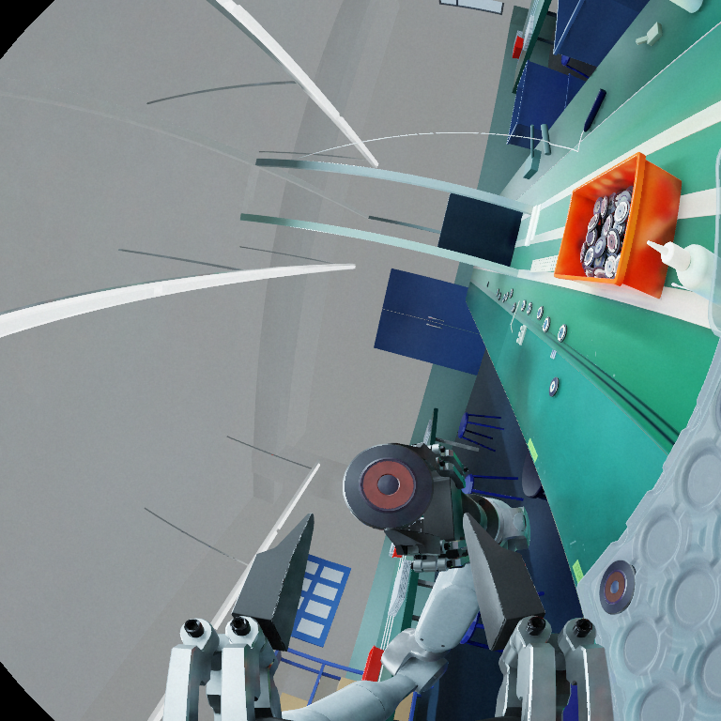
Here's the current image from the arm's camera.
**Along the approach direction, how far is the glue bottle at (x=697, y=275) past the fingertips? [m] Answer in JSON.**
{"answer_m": 0.145}

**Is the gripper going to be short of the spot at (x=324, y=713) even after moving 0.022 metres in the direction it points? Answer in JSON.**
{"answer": true}

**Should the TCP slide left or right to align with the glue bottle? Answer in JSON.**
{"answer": "right"}

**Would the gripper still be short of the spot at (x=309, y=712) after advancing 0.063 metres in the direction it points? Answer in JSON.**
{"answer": false}

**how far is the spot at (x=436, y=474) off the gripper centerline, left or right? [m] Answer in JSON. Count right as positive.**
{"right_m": 0.039}

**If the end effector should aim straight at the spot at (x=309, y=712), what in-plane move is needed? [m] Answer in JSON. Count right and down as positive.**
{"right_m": -0.103, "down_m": 0.413}

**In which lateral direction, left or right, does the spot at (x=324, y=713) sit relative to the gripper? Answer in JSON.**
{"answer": "left"}

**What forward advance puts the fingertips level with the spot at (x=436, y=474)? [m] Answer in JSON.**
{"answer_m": 0.124}

